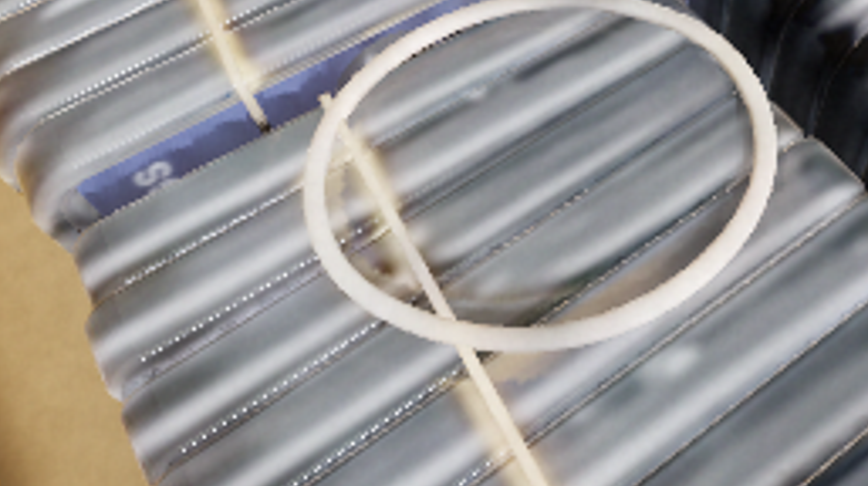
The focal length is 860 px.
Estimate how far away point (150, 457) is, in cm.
8.3
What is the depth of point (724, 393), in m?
0.084
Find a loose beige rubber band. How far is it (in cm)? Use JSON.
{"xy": [552, 1], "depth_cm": 10.8}
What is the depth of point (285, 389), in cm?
8.6
